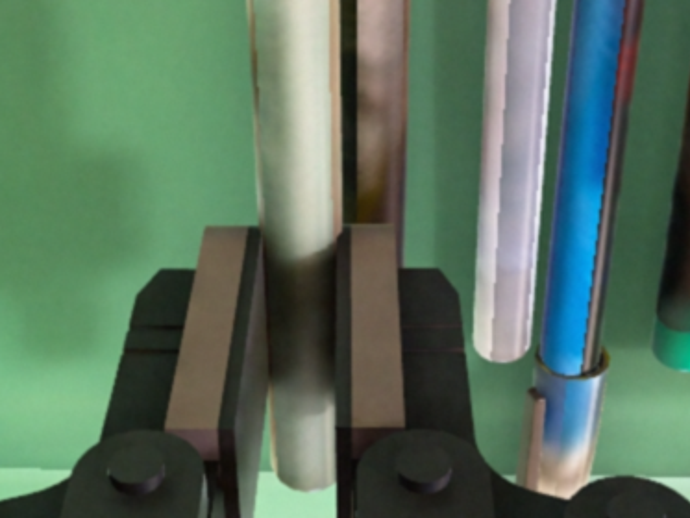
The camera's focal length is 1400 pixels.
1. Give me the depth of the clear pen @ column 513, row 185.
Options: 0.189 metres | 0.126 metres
0.189 metres
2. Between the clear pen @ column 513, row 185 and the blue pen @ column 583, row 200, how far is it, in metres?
0.010 metres.
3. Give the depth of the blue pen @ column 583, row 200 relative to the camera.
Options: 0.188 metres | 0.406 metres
0.188 metres
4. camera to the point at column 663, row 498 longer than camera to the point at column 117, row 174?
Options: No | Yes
No
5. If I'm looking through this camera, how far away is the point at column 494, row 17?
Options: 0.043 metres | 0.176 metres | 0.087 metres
0.176 metres
